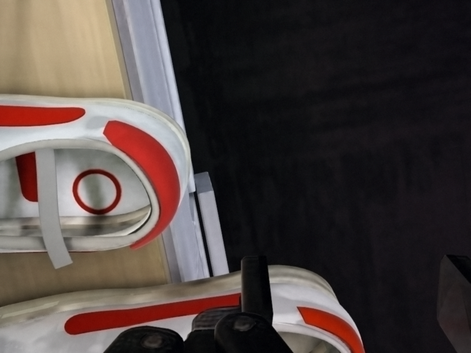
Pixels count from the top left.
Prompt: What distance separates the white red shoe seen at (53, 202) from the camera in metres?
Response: Approximately 0.240 metres.

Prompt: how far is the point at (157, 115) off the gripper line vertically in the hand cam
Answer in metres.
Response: Up 0.029 metres.

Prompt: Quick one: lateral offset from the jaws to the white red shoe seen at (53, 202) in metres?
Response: Left 0.111 metres.

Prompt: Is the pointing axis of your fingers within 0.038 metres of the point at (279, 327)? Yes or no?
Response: No.

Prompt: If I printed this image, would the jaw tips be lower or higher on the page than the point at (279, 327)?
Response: Higher.

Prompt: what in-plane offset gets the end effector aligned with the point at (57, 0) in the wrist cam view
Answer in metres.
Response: Left 0.122 metres, up 0.082 metres.

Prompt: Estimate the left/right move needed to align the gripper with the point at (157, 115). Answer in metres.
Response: Left 0.072 metres.

